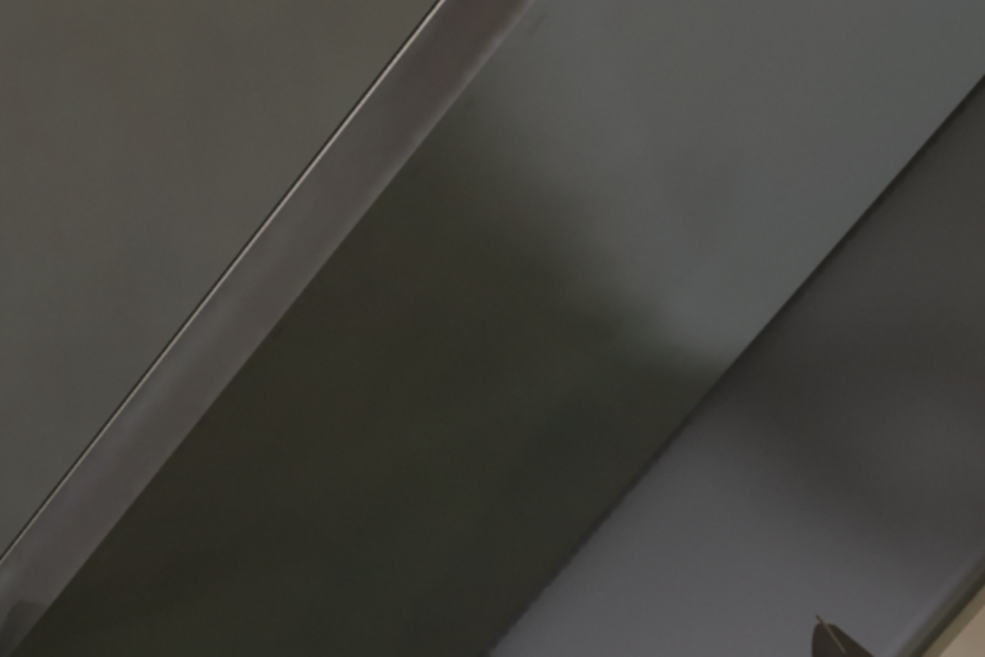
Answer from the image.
Does the direction the gripper faces take it within 4 centimeters of the spot at x=279, y=446?

Yes

For this image, determine the depth of the spot at x=279, y=446. Tell me briefly.

I'd say 19.0 centimeters.

